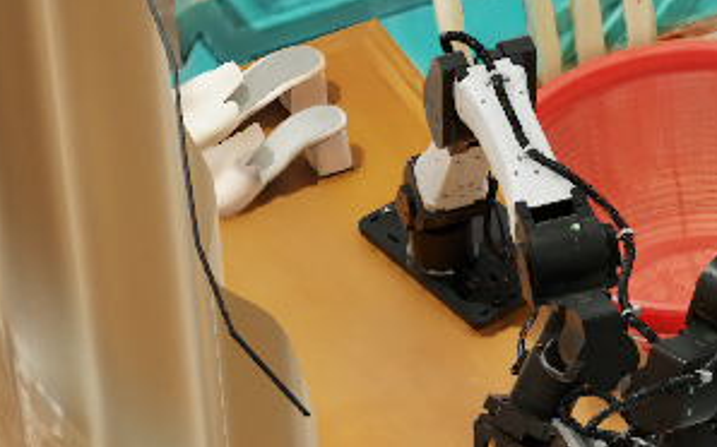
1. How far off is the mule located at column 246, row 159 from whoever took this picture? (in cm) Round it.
463 cm.
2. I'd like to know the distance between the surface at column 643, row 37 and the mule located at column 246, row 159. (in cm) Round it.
58 cm.
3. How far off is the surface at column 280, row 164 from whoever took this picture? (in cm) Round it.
464 cm.
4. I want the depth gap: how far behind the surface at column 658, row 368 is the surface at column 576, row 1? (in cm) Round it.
128 cm.
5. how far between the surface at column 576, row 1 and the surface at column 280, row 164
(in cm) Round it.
49 cm.
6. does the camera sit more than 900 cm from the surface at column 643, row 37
No.
